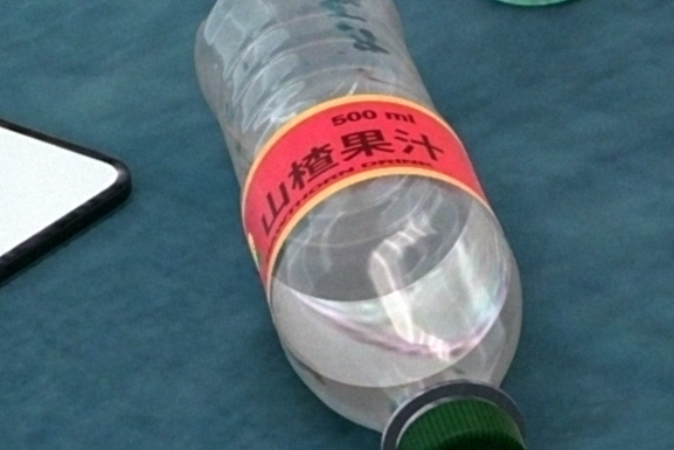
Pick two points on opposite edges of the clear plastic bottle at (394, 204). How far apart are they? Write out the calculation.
Physical span ~ 6.0 cm
Edge pixels: (254, 259), (475, 173)
Span in the image = sqrt((475 - 254)**2 + (259 - 173)**2) = 237 px
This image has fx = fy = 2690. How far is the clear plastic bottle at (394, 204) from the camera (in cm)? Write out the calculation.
Depth = focal length * physical span / span in the image = 2690 * 6.0 / 237 = 68.1 cm
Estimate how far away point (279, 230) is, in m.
0.669
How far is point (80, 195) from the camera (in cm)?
77.7
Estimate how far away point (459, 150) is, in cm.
69.6
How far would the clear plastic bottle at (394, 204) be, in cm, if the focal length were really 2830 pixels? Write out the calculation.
Depth = focal length * physical span / span in the image = 2830 * 6.0 / 237 = 71.6 cm
